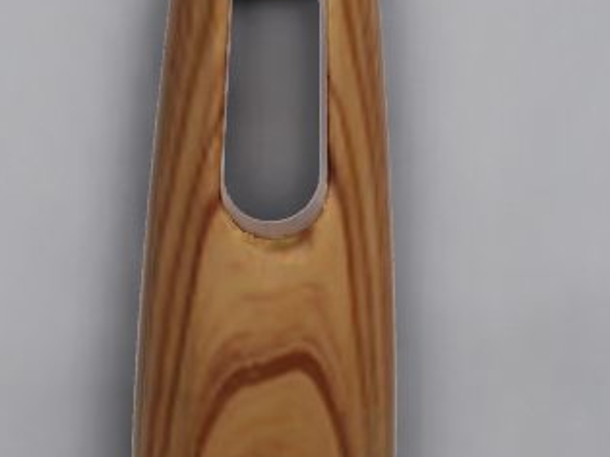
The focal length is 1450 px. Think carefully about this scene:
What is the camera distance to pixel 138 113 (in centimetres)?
13.4

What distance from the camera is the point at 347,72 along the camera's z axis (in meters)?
0.12

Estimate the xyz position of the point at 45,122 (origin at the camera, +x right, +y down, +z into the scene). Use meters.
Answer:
(-0.024, -0.010, 0.134)

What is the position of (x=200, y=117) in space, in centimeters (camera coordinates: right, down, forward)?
(-0.9, -0.9, 12.1)

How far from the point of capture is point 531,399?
142mm

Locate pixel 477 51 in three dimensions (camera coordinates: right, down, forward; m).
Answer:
(0.016, -0.016, 0.136)

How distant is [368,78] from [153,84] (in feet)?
0.07

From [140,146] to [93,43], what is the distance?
10 mm

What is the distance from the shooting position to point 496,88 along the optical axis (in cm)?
13.6

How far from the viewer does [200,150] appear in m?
0.12

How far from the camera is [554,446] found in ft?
0.47

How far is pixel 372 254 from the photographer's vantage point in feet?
0.41

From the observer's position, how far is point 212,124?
12.1 centimetres

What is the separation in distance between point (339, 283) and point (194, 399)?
1.6 cm

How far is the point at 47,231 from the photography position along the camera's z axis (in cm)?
13.5
